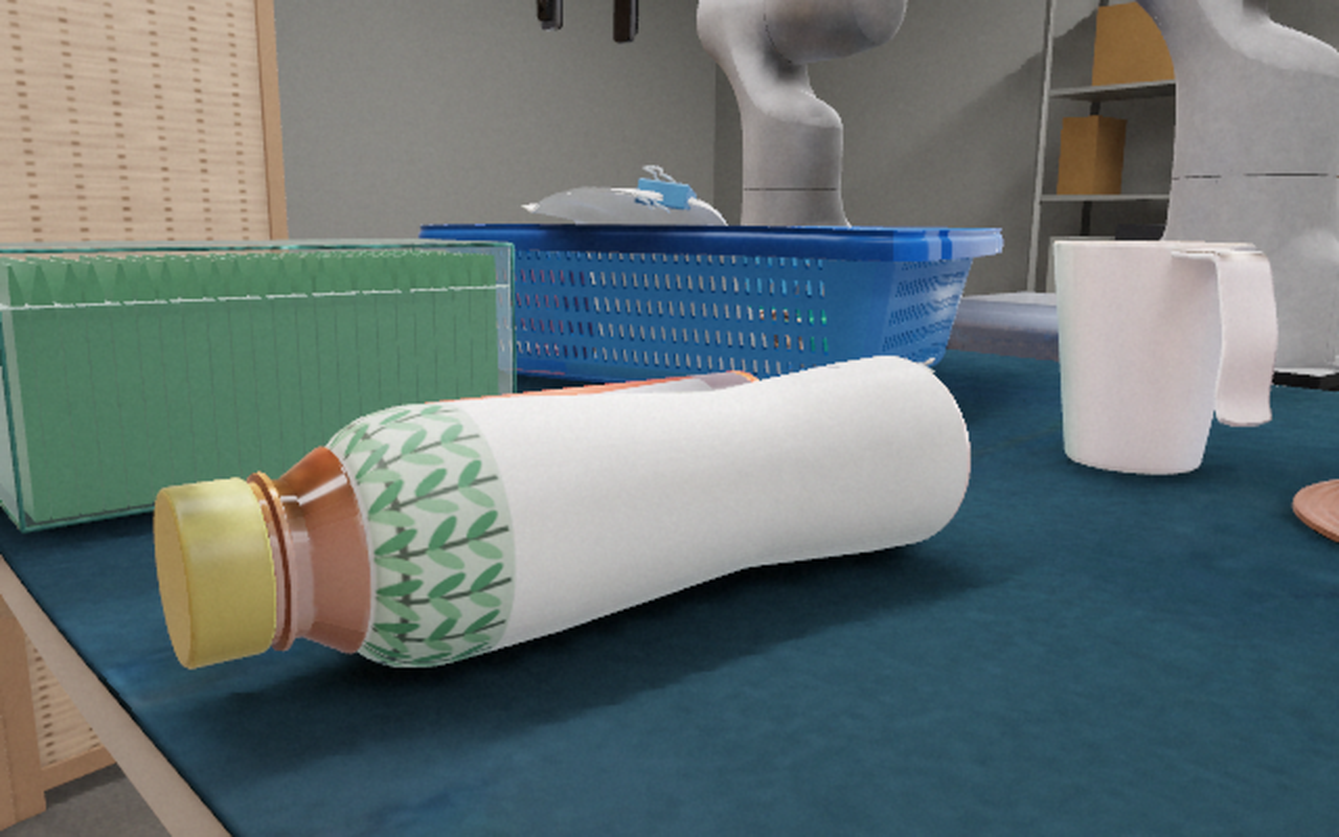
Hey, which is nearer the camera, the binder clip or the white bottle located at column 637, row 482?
the white bottle
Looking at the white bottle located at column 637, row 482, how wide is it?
2.1 inches
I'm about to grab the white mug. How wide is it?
3.7 inches
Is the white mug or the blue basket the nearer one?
the white mug
